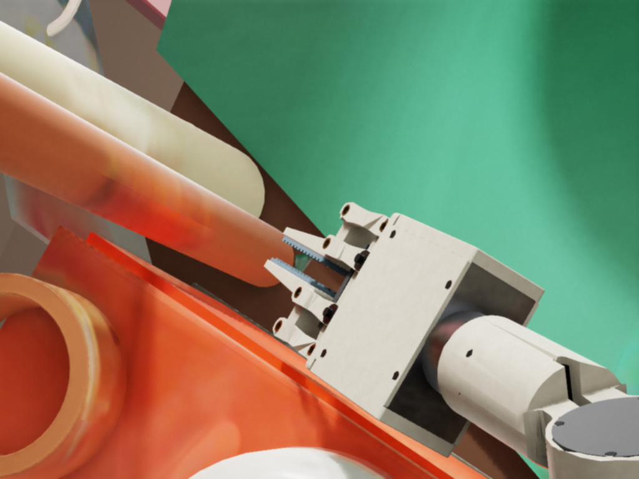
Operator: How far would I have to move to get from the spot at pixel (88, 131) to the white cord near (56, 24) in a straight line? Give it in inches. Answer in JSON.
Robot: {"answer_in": 9.8}
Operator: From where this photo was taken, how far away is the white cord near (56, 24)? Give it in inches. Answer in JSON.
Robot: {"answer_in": 40.3}
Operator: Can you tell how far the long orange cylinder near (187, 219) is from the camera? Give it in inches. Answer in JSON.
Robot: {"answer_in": 35.9}
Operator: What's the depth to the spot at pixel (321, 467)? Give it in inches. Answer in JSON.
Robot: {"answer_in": 30.4}
